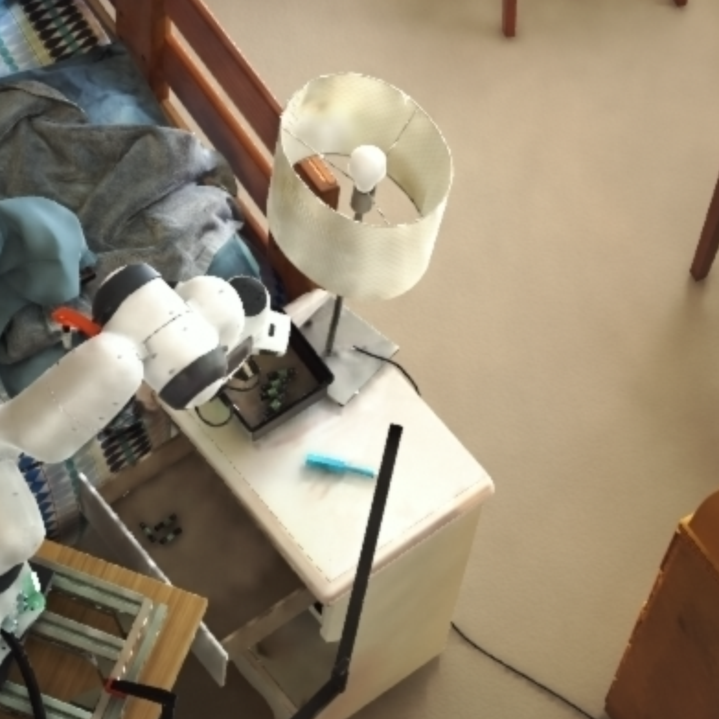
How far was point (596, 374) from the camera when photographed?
5190 mm

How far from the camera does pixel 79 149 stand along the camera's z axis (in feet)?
14.55

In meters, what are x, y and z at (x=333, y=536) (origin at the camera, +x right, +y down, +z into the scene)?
(-0.042, 0.286, 4.189)

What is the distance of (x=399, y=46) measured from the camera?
218.92 inches

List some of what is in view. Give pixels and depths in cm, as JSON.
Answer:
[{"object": "table lamp", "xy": [361, 116], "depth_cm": 398.4}]

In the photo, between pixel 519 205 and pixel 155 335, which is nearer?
pixel 155 335

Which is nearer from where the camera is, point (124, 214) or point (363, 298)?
point (363, 298)

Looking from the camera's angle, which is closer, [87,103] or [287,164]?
[287,164]

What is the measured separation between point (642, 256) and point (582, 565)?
0.73 m

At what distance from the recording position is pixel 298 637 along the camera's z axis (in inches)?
185.81

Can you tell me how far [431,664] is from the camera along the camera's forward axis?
15.888 feet

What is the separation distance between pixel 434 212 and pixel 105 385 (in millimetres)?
602

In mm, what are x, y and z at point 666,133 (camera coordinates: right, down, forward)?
(651, -480, 5503)

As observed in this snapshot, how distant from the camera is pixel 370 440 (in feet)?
14.05

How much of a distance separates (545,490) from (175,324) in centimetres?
165.2

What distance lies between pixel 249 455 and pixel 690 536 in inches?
28.66

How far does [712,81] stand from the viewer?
5581mm

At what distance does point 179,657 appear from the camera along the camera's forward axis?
3936mm
